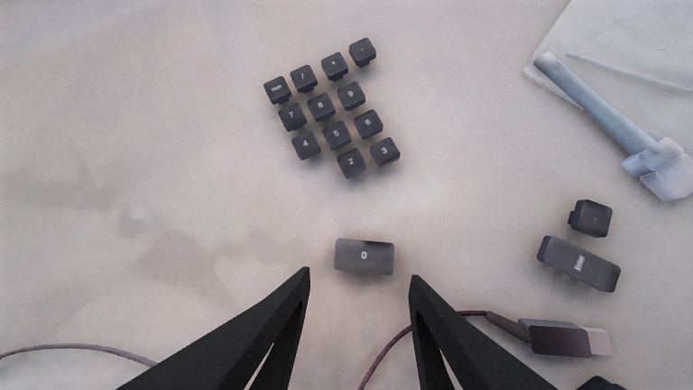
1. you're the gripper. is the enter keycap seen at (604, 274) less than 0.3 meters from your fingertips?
yes
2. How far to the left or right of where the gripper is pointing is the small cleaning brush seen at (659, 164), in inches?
Best guess: 6.8 inches right.
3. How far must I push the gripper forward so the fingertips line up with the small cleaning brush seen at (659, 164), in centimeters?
The small cleaning brush seen at (659, 164): 6.0 centimeters.
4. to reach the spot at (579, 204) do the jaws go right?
yes
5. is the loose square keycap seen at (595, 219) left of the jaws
no
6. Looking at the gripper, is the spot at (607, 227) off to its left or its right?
From what I can see, right.
